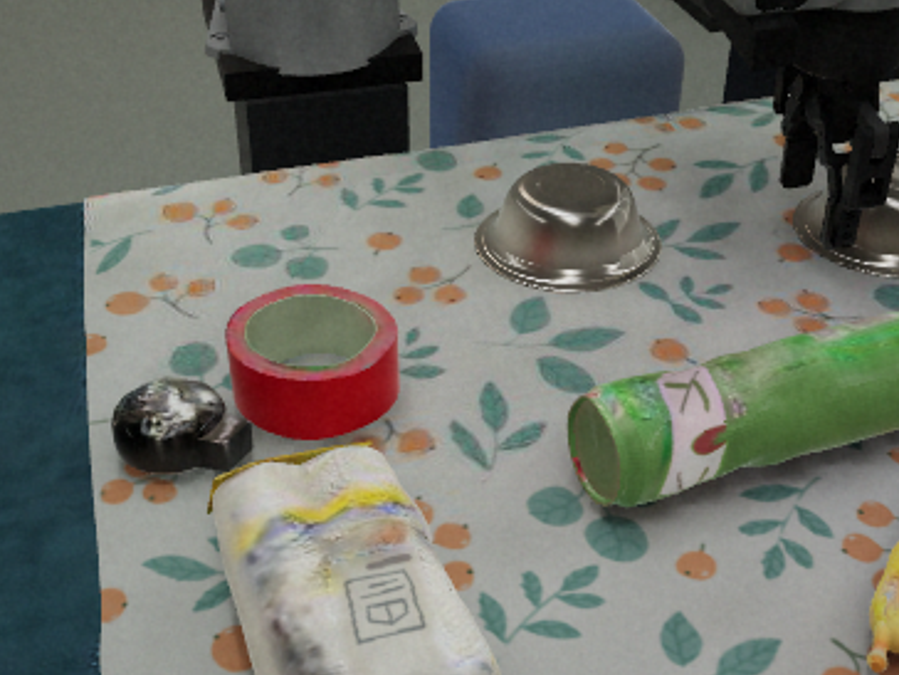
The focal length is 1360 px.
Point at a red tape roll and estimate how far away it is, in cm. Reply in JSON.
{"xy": [309, 401], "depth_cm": 76.9}
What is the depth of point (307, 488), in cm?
69.5
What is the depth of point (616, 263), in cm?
91.5
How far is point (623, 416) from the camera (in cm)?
69.9
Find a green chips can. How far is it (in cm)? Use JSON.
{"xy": [729, 424], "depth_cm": 71.1}
